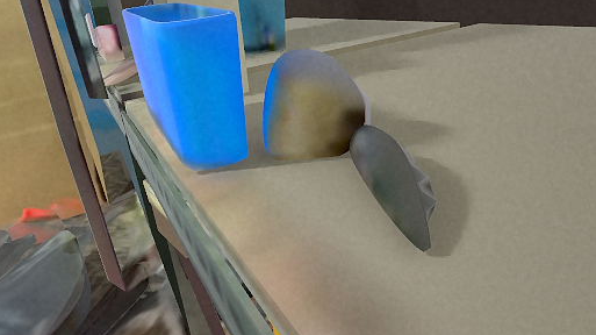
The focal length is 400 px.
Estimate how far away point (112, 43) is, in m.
0.55
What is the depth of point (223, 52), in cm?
16.1
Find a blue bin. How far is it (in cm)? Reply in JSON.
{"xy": [196, 107], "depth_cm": 16.7}
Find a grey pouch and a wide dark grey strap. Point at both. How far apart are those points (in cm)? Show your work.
Grey pouch: at (403, 175), depth ≈ 13.2 cm
Wide dark grey strap: at (117, 307), depth ≈ 50.0 cm
Offset across the image ≈ 28.1 cm
Depth offset = 50.0 - 13.2 = 36.8 cm
Distance = √(offset across the image² + depth offset²) = √(28.1² + 36.8²) = 46.3 cm
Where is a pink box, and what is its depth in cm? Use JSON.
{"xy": [106, 50], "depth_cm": 55.1}
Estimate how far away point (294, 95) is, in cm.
17.3
